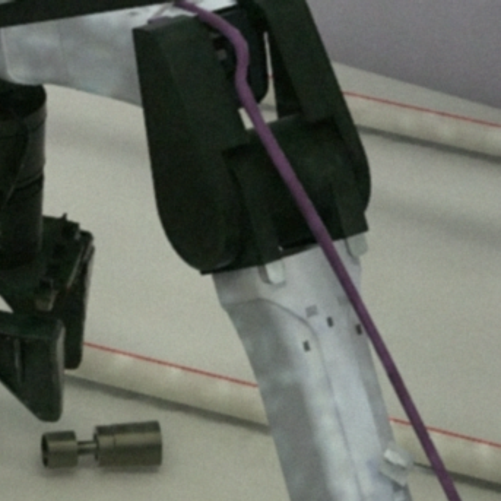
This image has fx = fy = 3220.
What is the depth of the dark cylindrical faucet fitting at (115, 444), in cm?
203.9
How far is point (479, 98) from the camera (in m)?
2.42
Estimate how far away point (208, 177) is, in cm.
159.3
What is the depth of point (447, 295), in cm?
217.9
